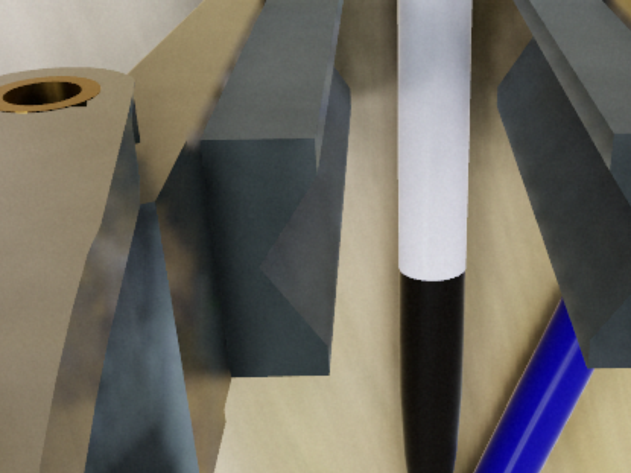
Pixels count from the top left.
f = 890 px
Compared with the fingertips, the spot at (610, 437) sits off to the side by 3.3 cm to the right.
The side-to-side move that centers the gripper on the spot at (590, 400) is 2.9 cm to the right.
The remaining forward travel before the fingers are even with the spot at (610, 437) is 0.5 cm.
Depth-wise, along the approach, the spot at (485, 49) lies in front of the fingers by 0.7 cm.
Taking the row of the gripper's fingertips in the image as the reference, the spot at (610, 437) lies below it.
